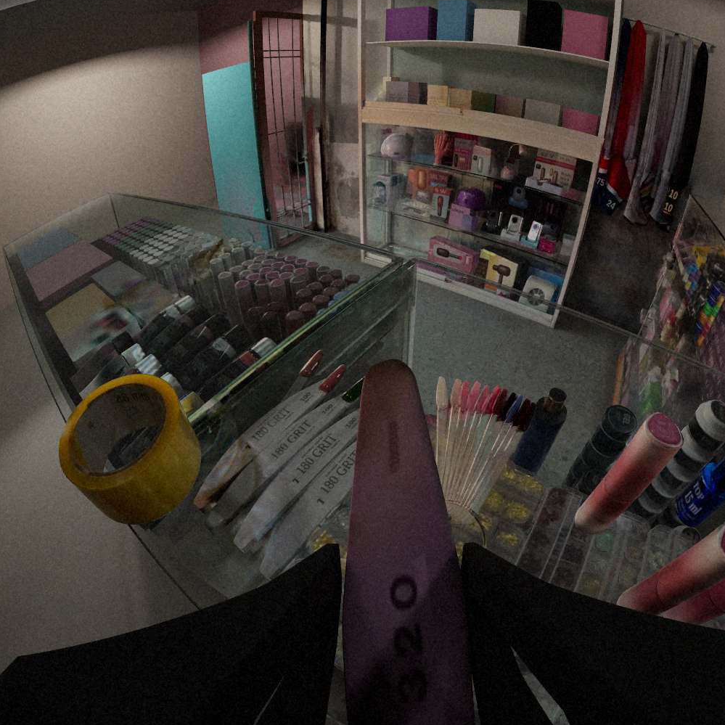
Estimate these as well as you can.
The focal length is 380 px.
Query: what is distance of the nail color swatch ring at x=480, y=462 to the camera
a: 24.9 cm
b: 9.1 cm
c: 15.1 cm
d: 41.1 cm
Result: a: 24.9 cm
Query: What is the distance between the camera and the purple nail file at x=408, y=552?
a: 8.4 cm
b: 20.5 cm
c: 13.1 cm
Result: a: 8.4 cm
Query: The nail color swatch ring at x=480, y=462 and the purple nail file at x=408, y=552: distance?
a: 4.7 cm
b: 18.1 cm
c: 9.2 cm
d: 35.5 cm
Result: b: 18.1 cm
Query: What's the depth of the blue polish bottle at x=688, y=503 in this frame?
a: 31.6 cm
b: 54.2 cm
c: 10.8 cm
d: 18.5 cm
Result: d: 18.5 cm
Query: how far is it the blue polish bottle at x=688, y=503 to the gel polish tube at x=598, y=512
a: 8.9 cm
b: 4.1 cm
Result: a: 8.9 cm
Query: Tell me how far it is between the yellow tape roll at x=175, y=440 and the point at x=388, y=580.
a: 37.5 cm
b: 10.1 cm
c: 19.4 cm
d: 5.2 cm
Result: c: 19.4 cm
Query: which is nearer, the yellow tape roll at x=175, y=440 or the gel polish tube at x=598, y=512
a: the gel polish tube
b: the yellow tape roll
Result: a: the gel polish tube
